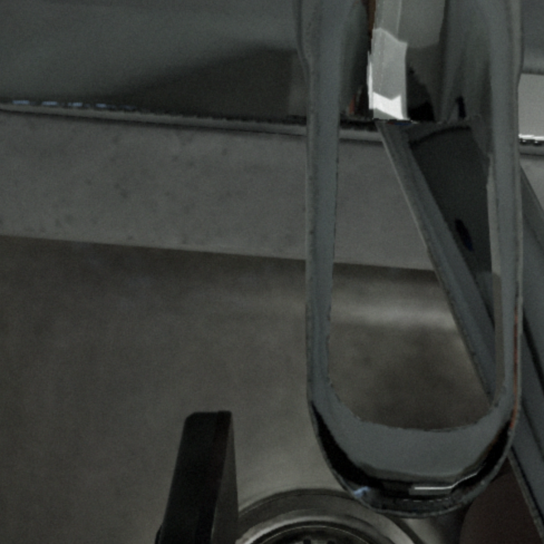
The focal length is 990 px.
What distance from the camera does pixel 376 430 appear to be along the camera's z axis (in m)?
0.135

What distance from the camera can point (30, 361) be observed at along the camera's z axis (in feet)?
1.440

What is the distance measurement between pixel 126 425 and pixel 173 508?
0.325 m

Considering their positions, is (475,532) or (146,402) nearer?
(475,532)

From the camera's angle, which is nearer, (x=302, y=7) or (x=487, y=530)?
(x=302, y=7)

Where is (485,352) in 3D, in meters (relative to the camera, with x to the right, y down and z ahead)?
(0.041, 0.015, 0.188)

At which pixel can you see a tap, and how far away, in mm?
(413, 34), 174 mm

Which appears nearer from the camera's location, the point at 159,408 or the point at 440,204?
the point at 440,204

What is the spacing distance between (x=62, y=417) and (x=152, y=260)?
79 mm

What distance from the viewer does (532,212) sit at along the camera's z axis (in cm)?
20.1

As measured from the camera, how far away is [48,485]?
43.9 cm

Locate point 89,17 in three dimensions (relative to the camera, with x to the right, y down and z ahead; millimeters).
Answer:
(-49, -69, 266)

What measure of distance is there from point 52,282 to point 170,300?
0.051m

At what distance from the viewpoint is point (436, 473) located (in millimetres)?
132

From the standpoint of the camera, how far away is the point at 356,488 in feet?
0.441

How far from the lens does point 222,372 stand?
0.434 meters

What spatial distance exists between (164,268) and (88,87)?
169mm

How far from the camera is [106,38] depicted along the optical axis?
0.265 metres
